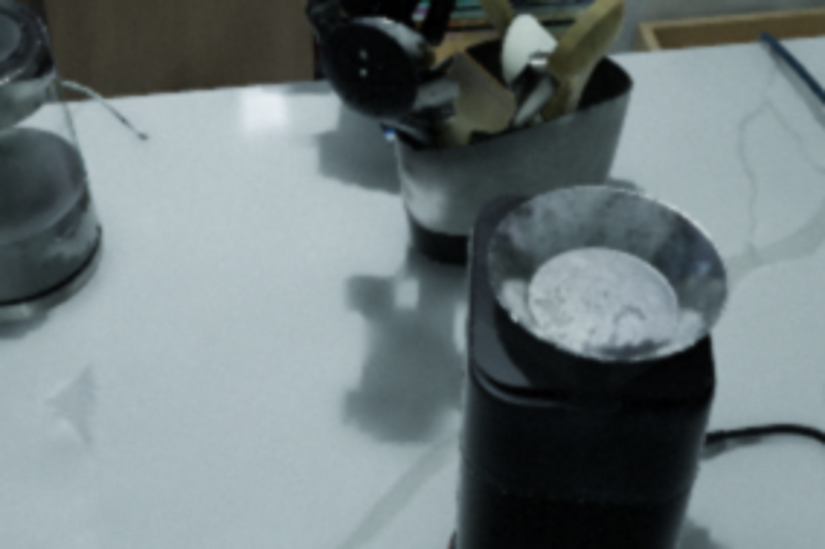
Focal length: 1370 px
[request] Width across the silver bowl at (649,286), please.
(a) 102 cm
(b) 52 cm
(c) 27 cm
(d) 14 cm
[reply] d
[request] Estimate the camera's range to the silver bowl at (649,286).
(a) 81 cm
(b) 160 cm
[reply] a
